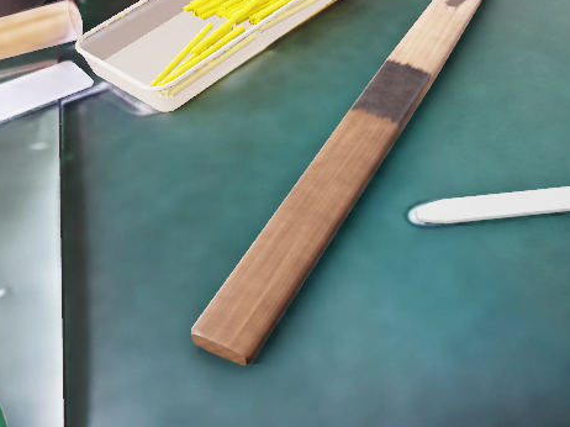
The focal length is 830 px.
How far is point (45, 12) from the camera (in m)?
0.434
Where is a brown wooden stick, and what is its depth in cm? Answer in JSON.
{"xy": [276, 273], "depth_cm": 33.1}
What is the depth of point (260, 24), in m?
0.439
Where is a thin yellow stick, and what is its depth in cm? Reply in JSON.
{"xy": [220, 29], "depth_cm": 45.4}
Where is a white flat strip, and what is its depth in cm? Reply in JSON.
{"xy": [481, 209], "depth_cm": 35.6}
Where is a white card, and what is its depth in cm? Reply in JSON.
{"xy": [45, 91], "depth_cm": 43.4}
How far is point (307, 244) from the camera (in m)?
0.341
